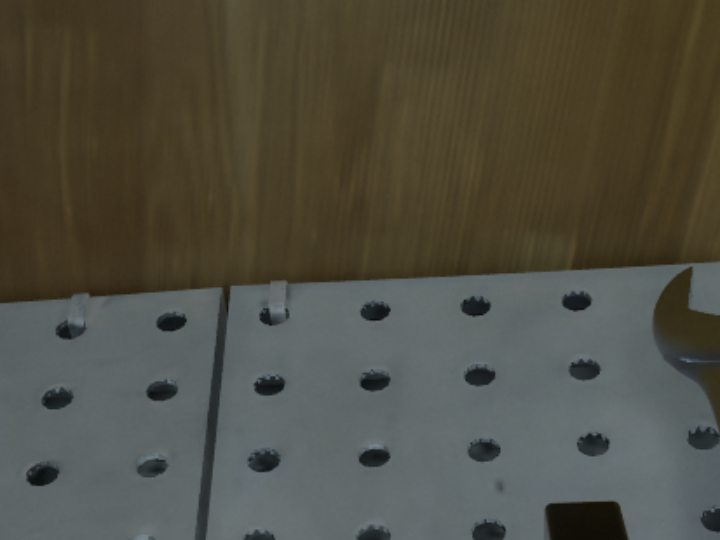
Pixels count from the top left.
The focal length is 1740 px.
Prompt: The spanner at x=713, y=363 nearer to the lens than the point at x=192, y=249?
Response: Yes.

Prompt: Tell me how far it is between the spanner at x=713, y=363 and the point at x=363, y=319. Answer in centimeters. Roughly is fine. Leave out the unit.
Response: 11

Prompt: What's the range from the camera to the point at x=292, y=199 in centimeters? Roughly is fine. Leave out the unit.
Response: 44

Prompt: If I'm looking through this camera, how far away is the point at x=630, y=49 in centimeters? Roughly is fine. Leave out the unit.
Response: 41

Prompt: Tell me the distance between the point at x=192, y=249 and the point at x=447, y=443. Answer in centimeters. Roughly is fine. Leave out the unit.
Response: 9

Prompt: What's the depth of the point at x=398, y=422 in this frame in centimeters? Roughly is fine. Leave out the unit.
Response: 41

